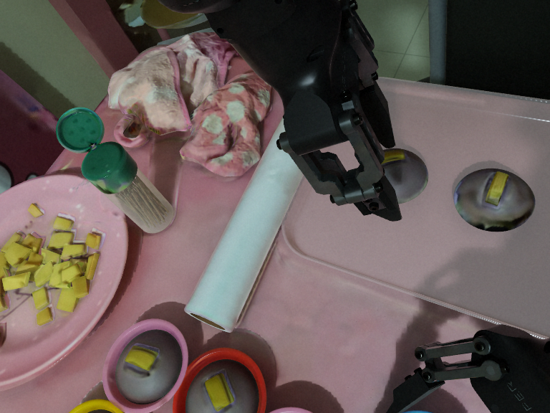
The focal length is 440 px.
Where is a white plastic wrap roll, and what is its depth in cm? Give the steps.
Position in the image: (248, 239)
Edge pixels: (232, 214), (275, 236)
Apparent size = sqrt((275 - 232)^2 + (236 - 214)^2) = 48 px
True size ≈ 4.5 cm
Depth = focal length * true size / apparent size = 440 * 4.5 / 48 = 41.2 cm
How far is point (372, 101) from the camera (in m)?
0.276
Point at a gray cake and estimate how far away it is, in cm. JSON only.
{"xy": [491, 206], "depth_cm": 35.9}
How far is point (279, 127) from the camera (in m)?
0.450
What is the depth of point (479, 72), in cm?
64.1
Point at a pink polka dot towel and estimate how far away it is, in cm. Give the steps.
Position in the image: (218, 134)
Edge pixels: (191, 111), (259, 130)
Apparent size = sqrt((259 - 191)^2 + (130 - 111)^2) = 71 px
True size ≈ 8.3 cm
Depth = focal length * true size / apparent size = 440 * 8.3 / 71 = 51.4 cm
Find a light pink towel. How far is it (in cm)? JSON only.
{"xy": [203, 69], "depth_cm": 56.6}
